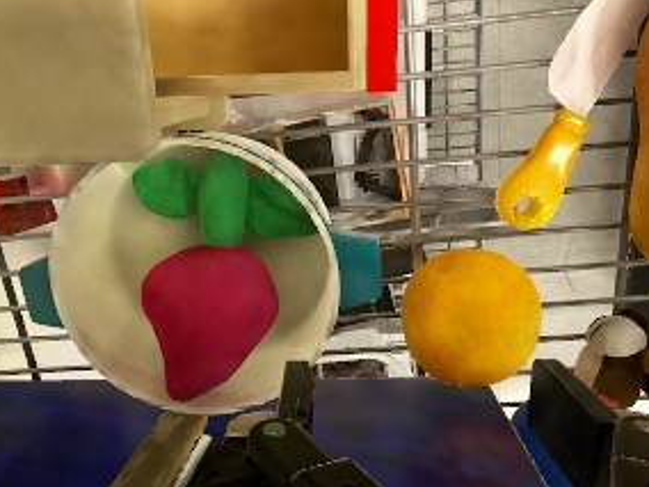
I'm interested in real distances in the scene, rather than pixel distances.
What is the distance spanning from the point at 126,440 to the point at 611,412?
20.3cm

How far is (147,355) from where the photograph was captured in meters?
0.28

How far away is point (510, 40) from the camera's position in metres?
0.94

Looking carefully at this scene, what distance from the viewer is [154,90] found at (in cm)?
17.0

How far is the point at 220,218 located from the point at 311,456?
0.557 feet

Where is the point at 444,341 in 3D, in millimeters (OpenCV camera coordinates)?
(51, 43, 236)

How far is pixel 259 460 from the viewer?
0.11 meters

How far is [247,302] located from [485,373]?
0.358 ft

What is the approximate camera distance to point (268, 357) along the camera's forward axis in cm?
28.4

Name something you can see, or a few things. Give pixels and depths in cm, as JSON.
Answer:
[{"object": "dark pink toy vegetable", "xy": [204, 328], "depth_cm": 24.2}, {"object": "toy knife", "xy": [577, 60], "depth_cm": 25.3}, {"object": "yellow-orange toy fruit", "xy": [449, 328], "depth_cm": 23.5}]

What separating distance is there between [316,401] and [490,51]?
2.694 ft

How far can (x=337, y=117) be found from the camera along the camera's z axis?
61.6 cm

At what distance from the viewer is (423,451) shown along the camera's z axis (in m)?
0.23

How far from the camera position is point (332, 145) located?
2.042ft

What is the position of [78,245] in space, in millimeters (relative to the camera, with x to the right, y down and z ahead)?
(-112, 2, 253)
